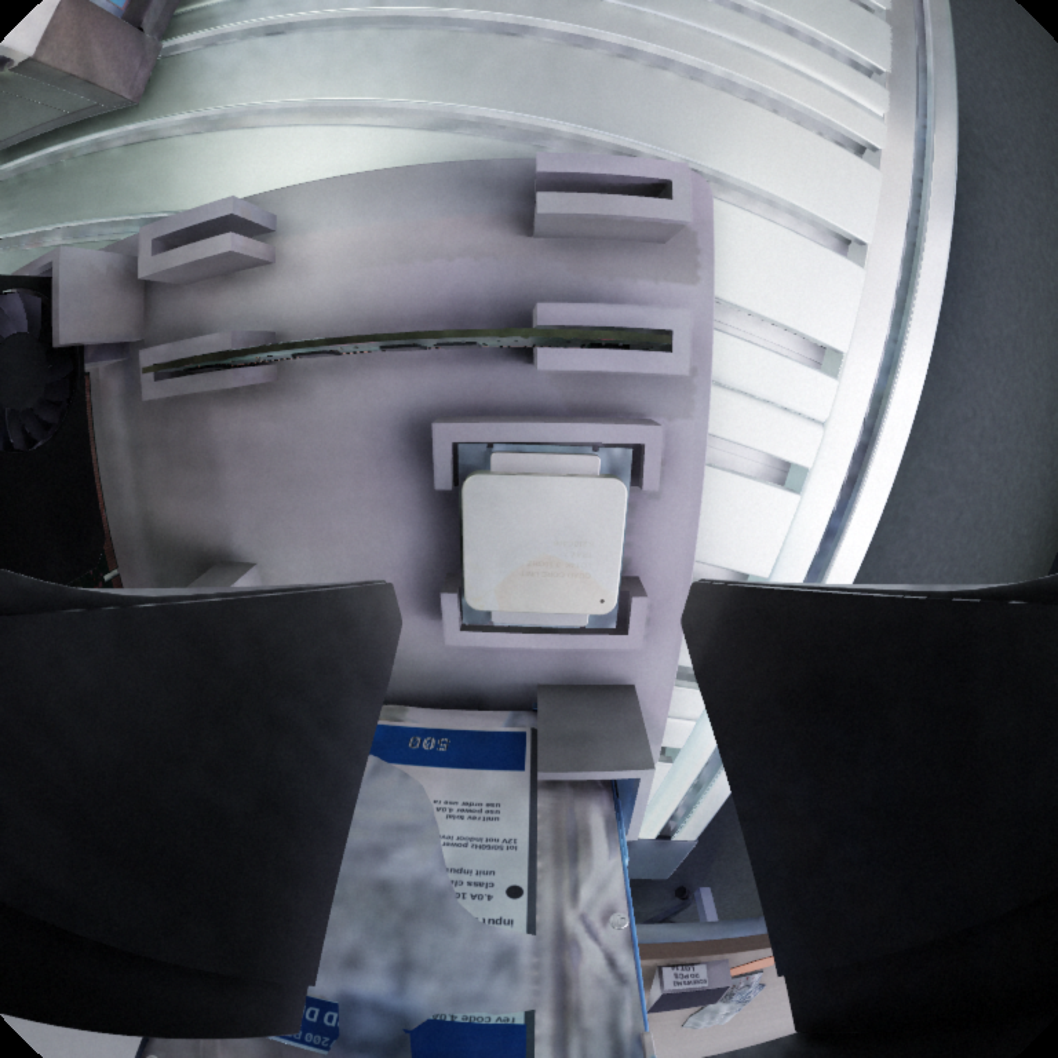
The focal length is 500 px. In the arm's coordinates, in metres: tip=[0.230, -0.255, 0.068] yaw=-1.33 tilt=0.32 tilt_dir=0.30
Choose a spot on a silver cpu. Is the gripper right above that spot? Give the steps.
Silver cpu: at (554, 558)
Where the gripper would land: (542, 534)
Error right in the picture ~ 0.003 m
Error up in the picture ~ -0.007 m
Picture right, in the arm's axes = (cos(yaw), sin(yaw)) = (cos(-1.33), sin(-1.33)) = (0.238, -0.971)
Picture up, in the arm's axes = (-sin(yaw), cos(yaw)) = (0.971, 0.238)
Move = error right * picture right + error up * picture up = 0.003 * (0.238, -0.971) + (-0.007) * (0.971, 0.238) = (-0.006, -0.005) m
New position = tip + move = (0.230, -0.255) + (-0.006, -0.005) = (0.224, -0.260) m
Length of the move = sqrt((-0.006)**2 + (-0.005)**2) = 0.008 m
Lined up (within 0.02 m)? 0.008 < 0.02, so yes
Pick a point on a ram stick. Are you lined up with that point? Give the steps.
Ram stick: at (554, 335)
Where the gripper would land: (542, 534)
Error right in the picture ~ 0.003 m
Error up in the picture ~ 0.049 m
Picture right, in the arm's axes = (cos(yaw), sin(yaw)) = (cos(-1.33), sin(-1.33)) = (0.238, -0.971)
Picture up, in the arm's axes = (-sin(yaw), cos(yaw)) = (0.971, 0.238)
Move = error right * picture right + error up * picture up = 0.003 * (0.238, -0.971) + 0.049 * (0.971, 0.238) = (0.048, 0.009) m
New position = tip + move = (0.230, -0.255) + (0.048, 0.009) = (0.278, -0.246) m
Length of the move = sqrt(0.048**2 + 0.009**2) = 0.049 m
Lined up (within 0.02 m)? 0.049 >= 0.02, so no
